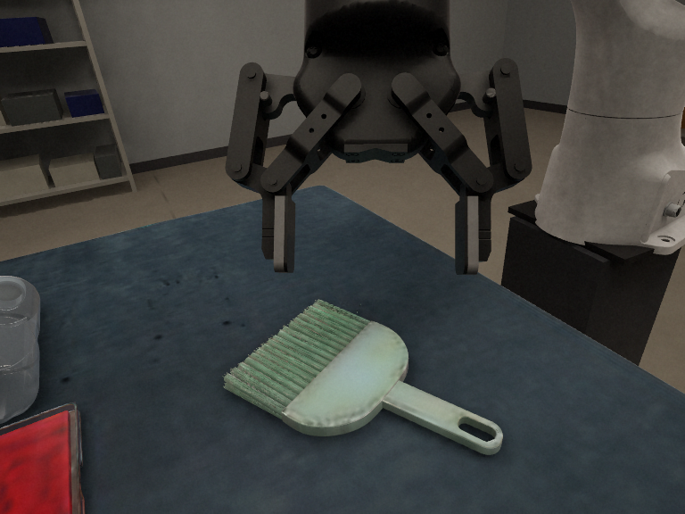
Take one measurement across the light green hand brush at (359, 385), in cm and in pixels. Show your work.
Real size ≈ 19.4 cm
Endpoints: (261, 346), (502, 443)
Apparent size = sqrt((502 - 261)^2 + (443 - 346)^2) = 260 px
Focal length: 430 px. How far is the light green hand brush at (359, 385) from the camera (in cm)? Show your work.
Distance = focal length * real size / apparent size = 430 * 19.4 / 260 = 32.1 cm
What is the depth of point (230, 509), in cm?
25.4
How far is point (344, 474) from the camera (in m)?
0.27
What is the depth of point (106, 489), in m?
0.27
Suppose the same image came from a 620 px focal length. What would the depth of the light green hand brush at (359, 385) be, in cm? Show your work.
Distance = focal length * real size / apparent size = 620 * 19.4 / 260 = 46.3 cm
